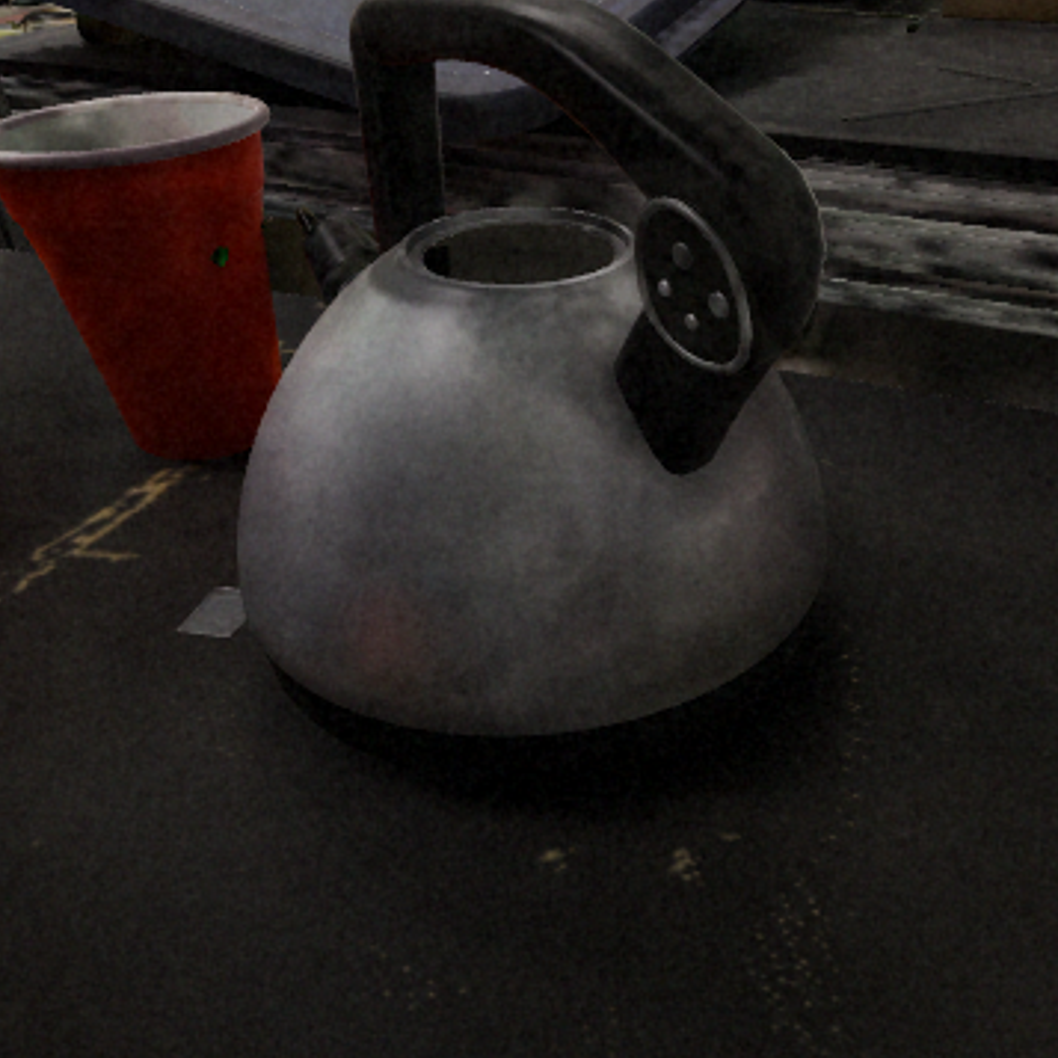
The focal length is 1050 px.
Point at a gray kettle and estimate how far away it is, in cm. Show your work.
Location: (546, 514)
Edges: (486, 779), (628, 24)
Size in the image = √((628 - 486)² + (779 - 24)²) = 768 px
Actual size ≈ 13.9 cm
Distance from the camera = focal length · actual size / size in the image = 1050 · 13.9 / 768 = 19.0 cm
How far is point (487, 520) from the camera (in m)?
0.189
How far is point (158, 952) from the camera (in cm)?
18.5
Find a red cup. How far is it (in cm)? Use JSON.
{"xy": [122, 214], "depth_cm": 27.5}
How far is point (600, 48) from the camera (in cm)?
17.1
